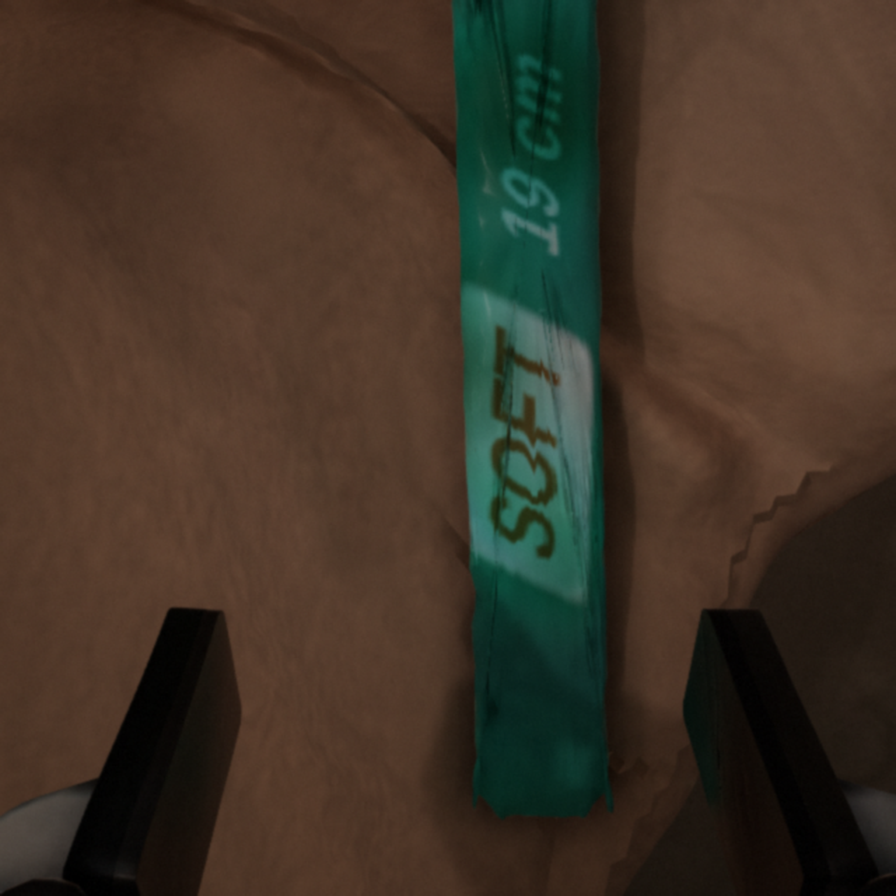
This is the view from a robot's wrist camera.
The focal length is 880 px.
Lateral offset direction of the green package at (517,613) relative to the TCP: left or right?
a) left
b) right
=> b) right
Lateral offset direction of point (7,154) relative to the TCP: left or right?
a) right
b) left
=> b) left
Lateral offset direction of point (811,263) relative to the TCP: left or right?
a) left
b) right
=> b) right
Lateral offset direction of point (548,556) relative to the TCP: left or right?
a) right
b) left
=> a) right
